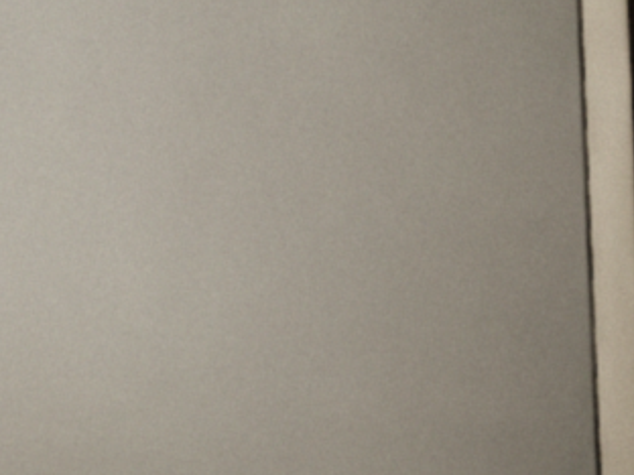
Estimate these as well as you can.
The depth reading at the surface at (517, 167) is 72 millimeters.
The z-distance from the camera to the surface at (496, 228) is 71 millimeters.
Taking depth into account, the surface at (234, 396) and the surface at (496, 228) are 19 millimeters apart.
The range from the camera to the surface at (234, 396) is 69 millimeters.
